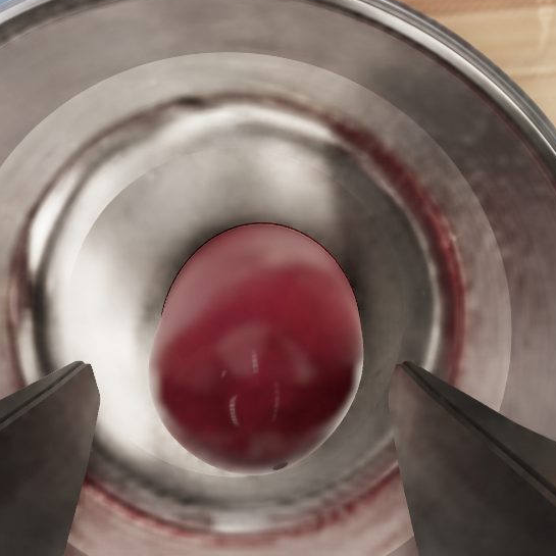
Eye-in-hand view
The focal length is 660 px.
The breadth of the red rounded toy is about 34 millimeters.
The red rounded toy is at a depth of 90 millimeters.
